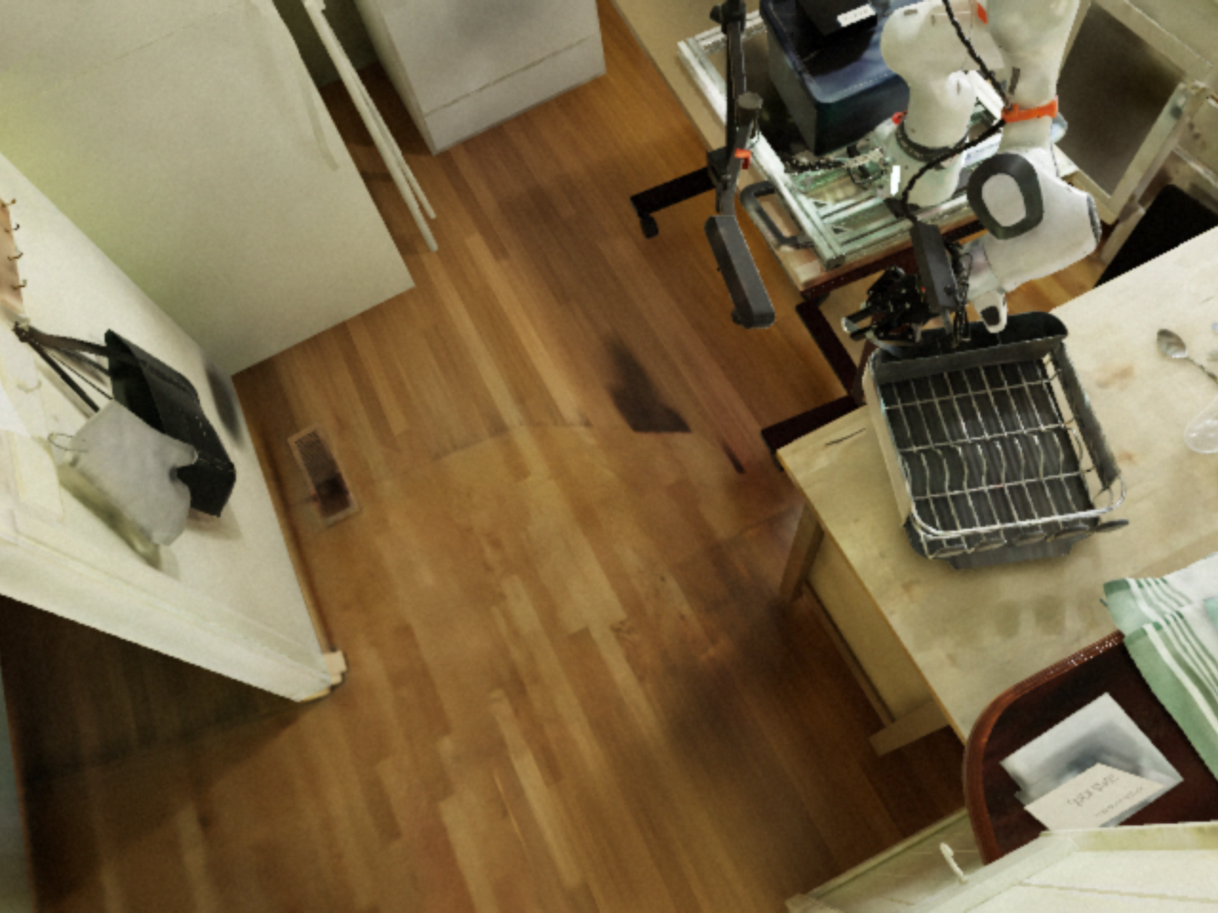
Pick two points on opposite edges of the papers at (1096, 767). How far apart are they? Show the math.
Actual size ≈ 18.7 cm
Endpoints: (1029, 812), (1144, 736)
Size in the image = √((1144 - 1029)² + (812 - 736)²) = 138 px
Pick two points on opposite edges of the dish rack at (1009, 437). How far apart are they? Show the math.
Actual size ≈ 34.1 cm
Endpoints: (885, 456), (1099, 424)
Size in the image = √((1099 - 885)² + (456 - 424)²) = 216 px
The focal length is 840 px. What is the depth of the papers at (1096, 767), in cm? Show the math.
Distance = focal length × actual size / size in the image = 840 × 18.7 / 138 = 113.8 cm
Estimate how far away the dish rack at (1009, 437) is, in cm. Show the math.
Distance = focal length × actual size / size in the image = 840 × 34.1 / 216 = 132.6 cm
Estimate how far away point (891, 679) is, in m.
1.87
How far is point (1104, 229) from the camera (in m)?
2.63
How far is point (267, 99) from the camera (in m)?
2.20
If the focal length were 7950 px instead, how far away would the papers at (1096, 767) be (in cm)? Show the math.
Distance = focal length × actual size / size in the image = 7950 × 18.7 / 138 = 1077.3 cm
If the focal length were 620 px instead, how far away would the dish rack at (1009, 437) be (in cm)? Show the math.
Distance = focal length × actual size / size in the image = 620 × 34.1 / 216 = 97.9 cm
